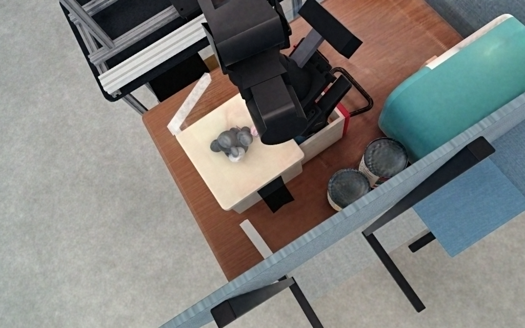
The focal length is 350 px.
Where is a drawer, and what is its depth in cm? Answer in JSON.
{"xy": [310, 149], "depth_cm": 58.0}
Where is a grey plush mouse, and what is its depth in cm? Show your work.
Location: (227, 139)
Endpoints: (223, 131), (248, 148)
Size in the image = sqrt((248 - 223)**2 + (148 - 131)**2) = 30 px
True size ~ 4.5 cm
Depth = focal length * true size / size in the image = 350 * 4.5 / 30 = 52.5 cm
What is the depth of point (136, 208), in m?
1.374
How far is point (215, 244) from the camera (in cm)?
61.2
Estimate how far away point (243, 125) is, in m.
0.555
